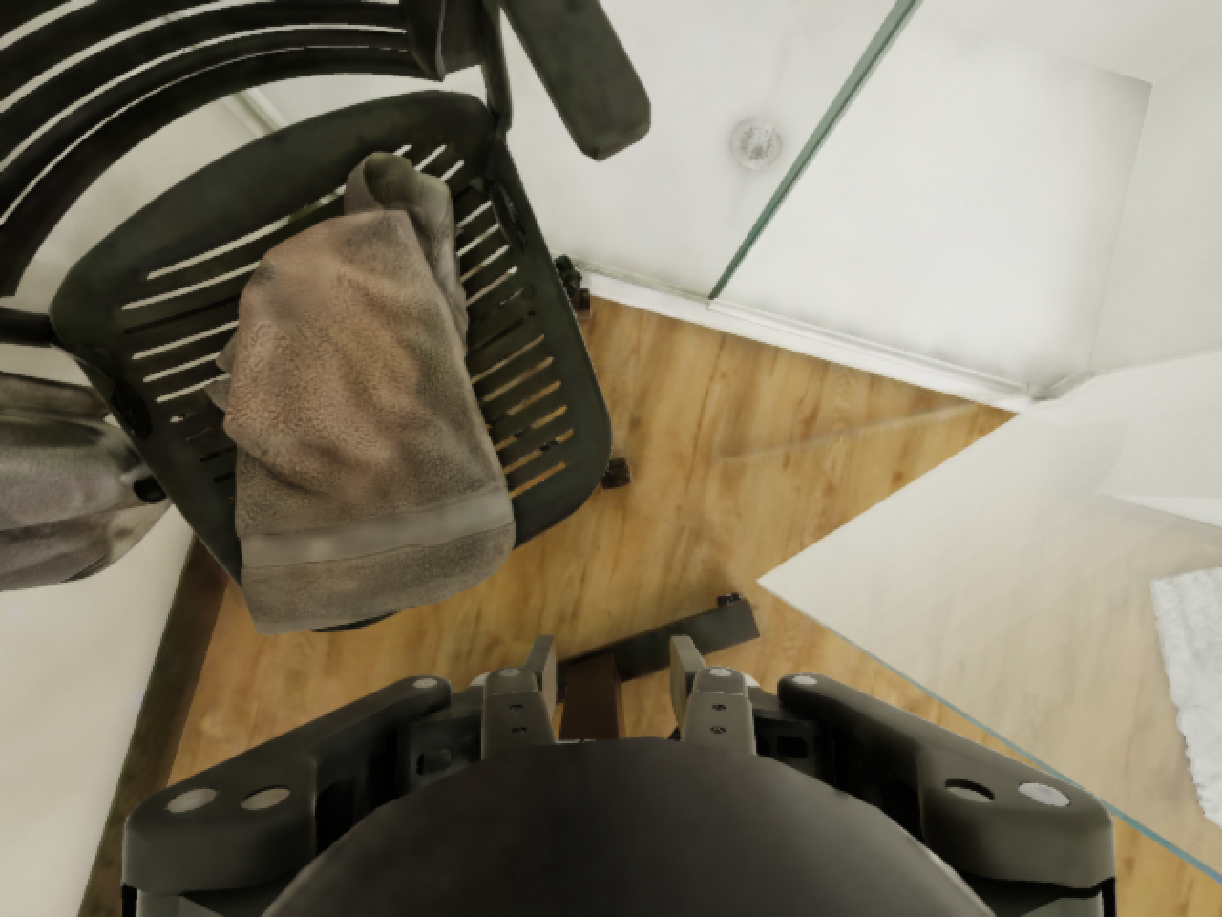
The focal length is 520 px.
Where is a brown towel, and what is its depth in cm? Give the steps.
Location: (388, 474)
Endpoints: (318, 223), (388, 612)
Size in the image = √((388 - 318)² + (612 - 223)²) = 395 px
Real size ≈ 36.6 cm
Distance from the camera = focal length × real size / size in the image = 520 × 36.6 / 395 = 48.2 cm
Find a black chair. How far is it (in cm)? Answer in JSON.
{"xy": [472, 29], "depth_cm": 41.6}
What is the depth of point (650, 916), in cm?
2.4
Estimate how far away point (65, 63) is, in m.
0.522
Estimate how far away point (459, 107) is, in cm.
52.5
